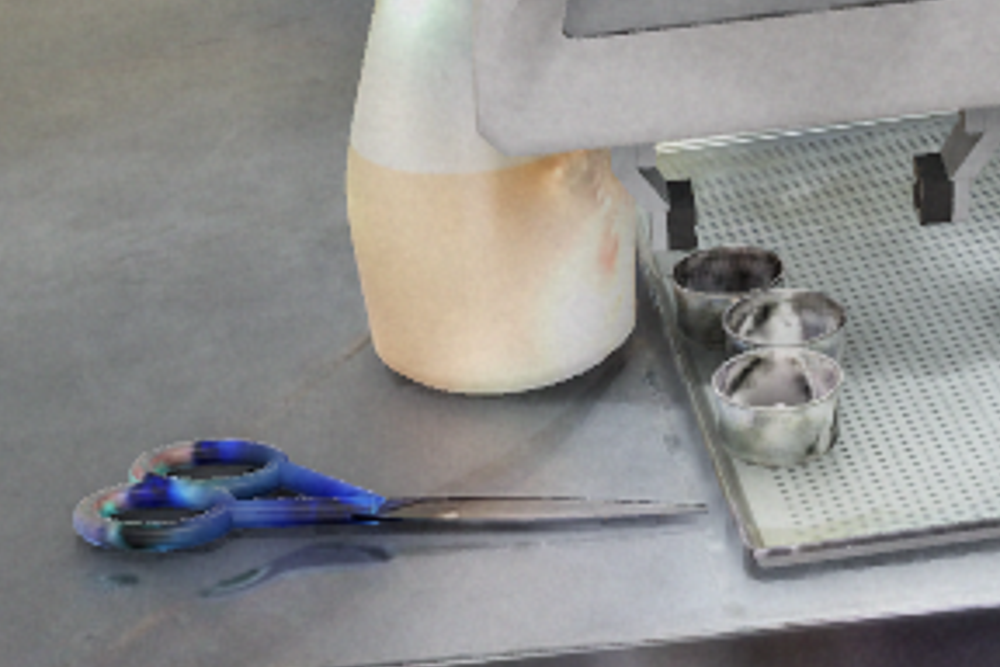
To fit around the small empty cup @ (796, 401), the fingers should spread 3.9 cm.
